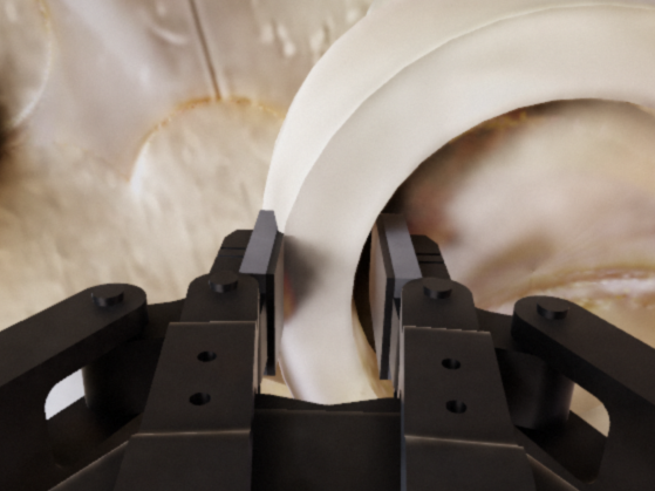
Report the depth value at point column 565, row 229.
Approx. 16.1 centimetres
Which has the larger distance to the camera, point column 114, row 62 or point column 461, row 161?
Point column 114, row 62
between point column 316, row 343 and point column 184, row 391 which is further from camera
Point column 316, row 343
Need the farther of point column 100, row 16 and point column 455, row 156 from the camera.
Point column 100, row 16
Distance, point column 184, row 391 to point column 565, row 229?
Approx. 11.2 centimetres
